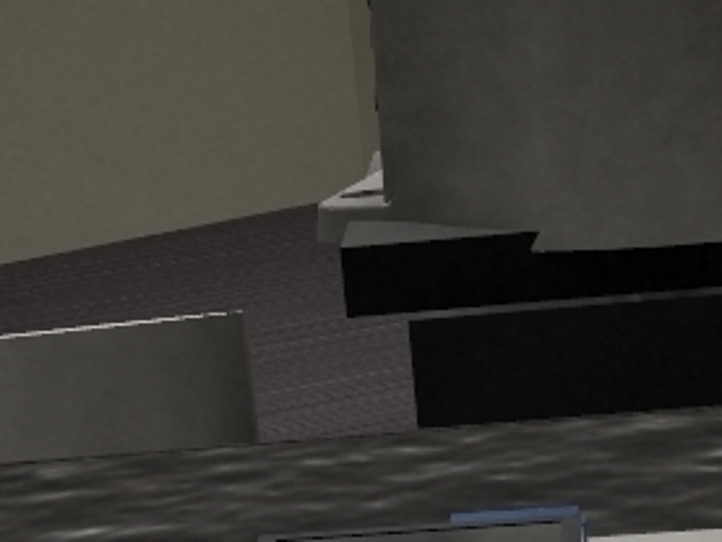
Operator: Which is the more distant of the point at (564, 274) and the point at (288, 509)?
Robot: the point at (564, 274)
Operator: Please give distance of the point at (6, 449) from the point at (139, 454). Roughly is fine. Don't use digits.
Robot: nine inches
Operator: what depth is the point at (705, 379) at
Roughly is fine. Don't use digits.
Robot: twenty-three inches
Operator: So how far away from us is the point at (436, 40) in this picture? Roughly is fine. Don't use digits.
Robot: twenty-four inches
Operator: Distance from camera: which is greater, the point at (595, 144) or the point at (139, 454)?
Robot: the point at (595, 144)
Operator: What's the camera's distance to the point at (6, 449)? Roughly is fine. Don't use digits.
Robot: twenty-six inches
